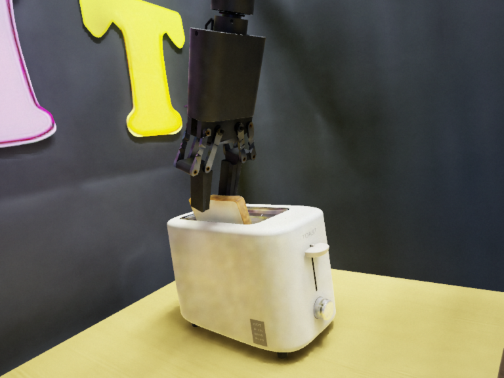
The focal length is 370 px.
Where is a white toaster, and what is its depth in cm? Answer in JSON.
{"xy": [294, 302], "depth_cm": 43.9}
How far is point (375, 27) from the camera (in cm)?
97.0
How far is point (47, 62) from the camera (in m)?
0.644
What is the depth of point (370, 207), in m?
1.094
